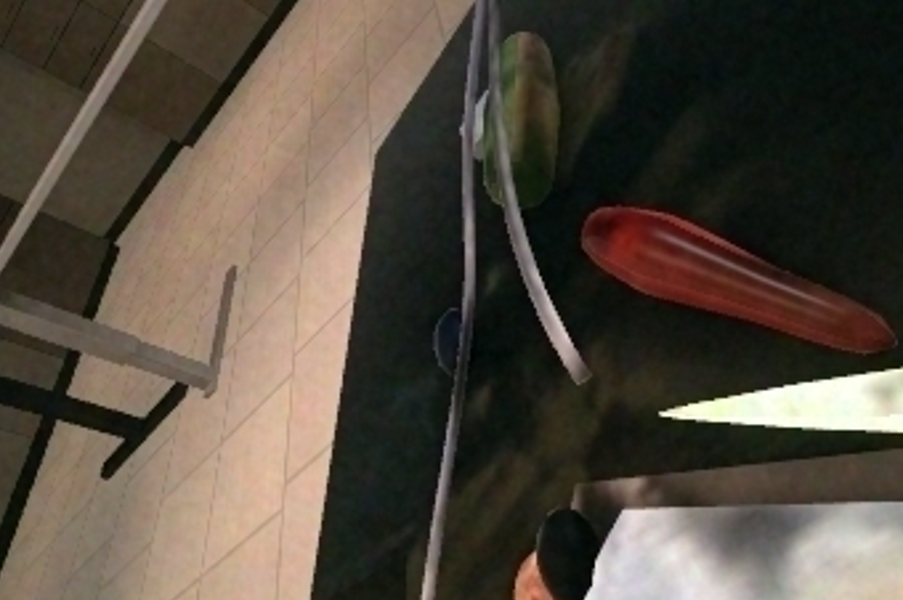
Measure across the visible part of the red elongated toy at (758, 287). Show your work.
True span ≈ 13.5 cm
Edges: (581, 228), (891, 332)
Span in the image = √((891 - 581)² + (332 - 228)²) = 327 px
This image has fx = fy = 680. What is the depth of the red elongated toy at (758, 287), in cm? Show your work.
Depth = focal length × true span / span in the image = 680 × 13.5 / 327 = 28.1 cm
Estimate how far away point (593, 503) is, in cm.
27.8
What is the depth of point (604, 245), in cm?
31.4
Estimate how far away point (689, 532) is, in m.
0.23
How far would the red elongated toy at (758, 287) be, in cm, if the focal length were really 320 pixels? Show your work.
Depth = focal length × true span / span in the image = 320 × 13.5 / 327 = 13.2 cm
